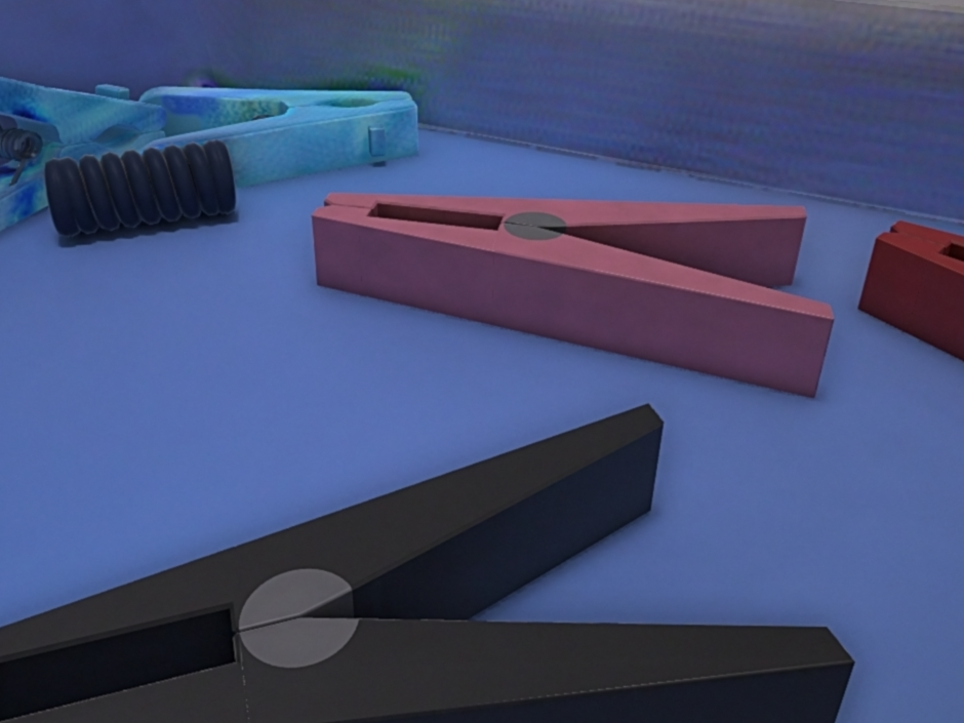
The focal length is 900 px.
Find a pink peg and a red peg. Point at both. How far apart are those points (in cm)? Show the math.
Pink peg: pixel (394, 247), depth ≈ 12.6 cm
Red peg: pixel (914, 274), depth ≈ 12.1 cm
Gap in the image plane ≈ 7.1 cm
Depth gap = 12.6 - 12.1 = 0.5 cm
Total distance = √(gap in the image plane² + depth gap²) = √(7.1² + 0.5²) = 7.1 cm
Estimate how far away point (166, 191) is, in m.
0.146
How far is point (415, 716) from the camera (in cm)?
6.1
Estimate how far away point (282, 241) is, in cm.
14.7
